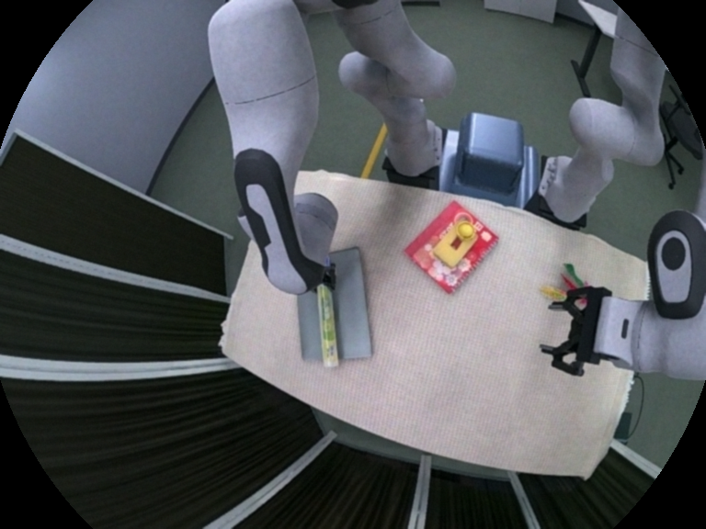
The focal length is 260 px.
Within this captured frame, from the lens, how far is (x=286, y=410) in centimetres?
110.1

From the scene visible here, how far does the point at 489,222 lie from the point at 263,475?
119.8 centimetres

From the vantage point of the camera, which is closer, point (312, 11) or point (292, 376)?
point (312, 11)

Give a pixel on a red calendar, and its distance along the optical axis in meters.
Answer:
(452,212), 0.669 meters

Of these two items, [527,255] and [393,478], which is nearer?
[527,255]

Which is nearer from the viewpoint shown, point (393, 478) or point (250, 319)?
point (250, 319)

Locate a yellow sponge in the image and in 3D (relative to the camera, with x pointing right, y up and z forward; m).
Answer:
(447,251), at (0.240, 0.034, 0.621)

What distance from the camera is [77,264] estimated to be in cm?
64.2

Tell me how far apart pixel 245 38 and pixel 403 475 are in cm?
150.2

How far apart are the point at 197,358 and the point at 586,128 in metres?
1.30

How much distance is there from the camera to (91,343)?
1.483ft

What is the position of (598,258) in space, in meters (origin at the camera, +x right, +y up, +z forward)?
(0.725, 0.018, 0.507)

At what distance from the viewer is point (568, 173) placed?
0.45 m

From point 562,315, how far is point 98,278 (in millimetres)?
1718

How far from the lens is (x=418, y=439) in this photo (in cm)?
56.7

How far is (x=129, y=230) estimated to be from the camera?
968 mm

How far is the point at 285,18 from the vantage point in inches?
5.84

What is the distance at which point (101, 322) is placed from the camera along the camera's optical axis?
0.56 meters

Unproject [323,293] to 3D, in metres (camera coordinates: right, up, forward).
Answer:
(-0.079, -0.076, 0.667)
